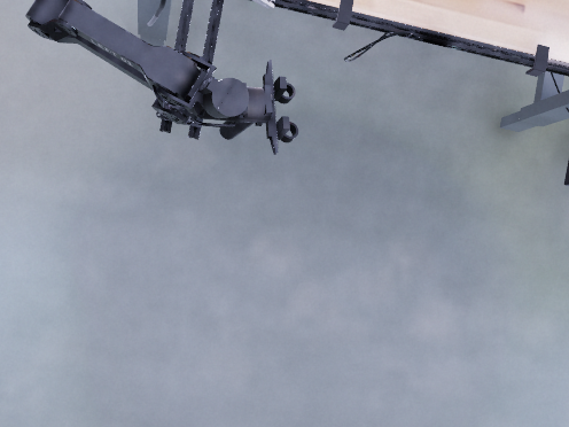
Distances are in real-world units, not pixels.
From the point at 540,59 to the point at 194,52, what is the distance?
3.505ft

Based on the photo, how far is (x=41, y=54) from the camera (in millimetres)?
2269

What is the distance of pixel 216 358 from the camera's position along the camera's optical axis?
2.311 m

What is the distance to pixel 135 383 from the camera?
226.7 cm

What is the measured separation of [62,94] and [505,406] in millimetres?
1608

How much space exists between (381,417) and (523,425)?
1.504 ft

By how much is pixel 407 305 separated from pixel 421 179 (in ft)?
1.260

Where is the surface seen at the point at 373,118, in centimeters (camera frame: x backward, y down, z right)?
(-243.0, -28.3, 26.7)

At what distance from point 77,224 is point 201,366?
1.753 feet

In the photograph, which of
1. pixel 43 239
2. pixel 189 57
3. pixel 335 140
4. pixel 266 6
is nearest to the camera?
pixel 189 57

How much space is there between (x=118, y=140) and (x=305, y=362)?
83.6cm

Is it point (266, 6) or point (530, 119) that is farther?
point (530, 119)

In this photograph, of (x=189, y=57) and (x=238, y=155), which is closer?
(x=189, y=57)

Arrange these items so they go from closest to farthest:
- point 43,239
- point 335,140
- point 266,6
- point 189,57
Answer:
point 189,57
point 266,6
point 43,239
point 335,140

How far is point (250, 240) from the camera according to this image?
2.346 metres

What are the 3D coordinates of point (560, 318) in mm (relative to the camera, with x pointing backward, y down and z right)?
(-2505, 328, 862)

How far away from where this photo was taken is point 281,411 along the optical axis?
2336mm

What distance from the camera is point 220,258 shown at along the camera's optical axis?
91.64 inches

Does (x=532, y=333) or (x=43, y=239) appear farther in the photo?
(x=532, y=333)

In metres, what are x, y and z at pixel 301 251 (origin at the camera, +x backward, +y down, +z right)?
(-2.370, 0.114, 0.049)

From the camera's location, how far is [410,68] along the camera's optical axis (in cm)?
245.8

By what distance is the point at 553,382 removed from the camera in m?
2.491

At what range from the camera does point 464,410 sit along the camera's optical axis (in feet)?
7.988
